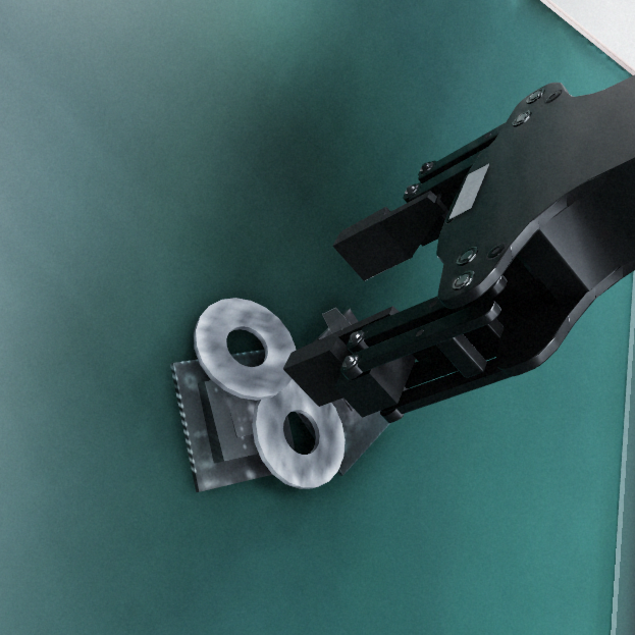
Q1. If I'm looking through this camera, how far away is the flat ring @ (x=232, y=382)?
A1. About 35.4 cm.

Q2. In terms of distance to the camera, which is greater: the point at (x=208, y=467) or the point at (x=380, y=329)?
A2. The point at (x=208, y=467) is the more distant one.

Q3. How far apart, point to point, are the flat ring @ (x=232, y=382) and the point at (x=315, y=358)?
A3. That's roughly 5.0 cm.

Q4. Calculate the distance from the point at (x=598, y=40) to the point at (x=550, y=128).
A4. My estimate is 25.9 cm.

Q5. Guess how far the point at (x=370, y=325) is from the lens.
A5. Maybe 30.1 cm.

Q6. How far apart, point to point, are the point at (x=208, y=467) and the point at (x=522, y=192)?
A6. Estimated: 13.0 cm.

